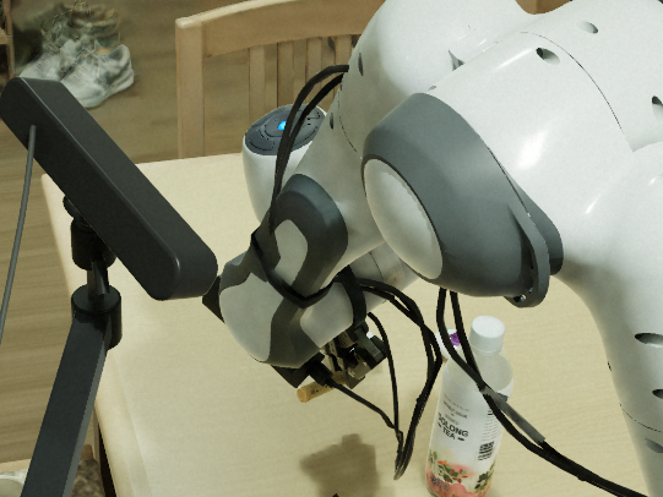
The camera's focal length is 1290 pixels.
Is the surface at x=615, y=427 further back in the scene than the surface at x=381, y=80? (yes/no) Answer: Yes
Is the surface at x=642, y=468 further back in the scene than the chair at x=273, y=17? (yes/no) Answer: No
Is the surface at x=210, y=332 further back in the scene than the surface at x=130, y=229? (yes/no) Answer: Yes
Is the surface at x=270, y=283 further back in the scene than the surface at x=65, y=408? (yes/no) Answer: Yes
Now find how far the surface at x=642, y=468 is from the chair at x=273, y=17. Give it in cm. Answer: Estimated: 129.4 cm.
